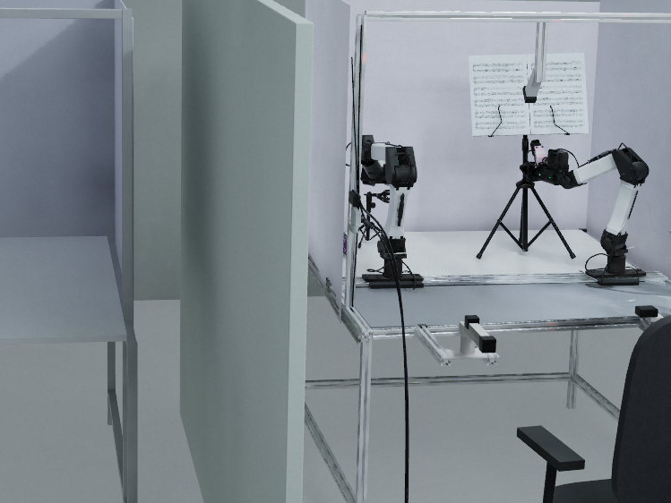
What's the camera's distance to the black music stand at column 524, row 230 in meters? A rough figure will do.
About 5.8 metres.

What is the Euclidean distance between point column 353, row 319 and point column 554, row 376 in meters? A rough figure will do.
About 1.7 metres.

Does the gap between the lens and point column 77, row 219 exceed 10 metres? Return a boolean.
False

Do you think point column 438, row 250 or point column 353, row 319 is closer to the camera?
Point column 353, row 319.

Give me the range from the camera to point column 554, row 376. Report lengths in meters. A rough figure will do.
About 6.4 metres.

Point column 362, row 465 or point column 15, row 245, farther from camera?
Point column 15, row 245.

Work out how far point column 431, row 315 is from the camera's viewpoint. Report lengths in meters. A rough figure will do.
About 5.0 metres.

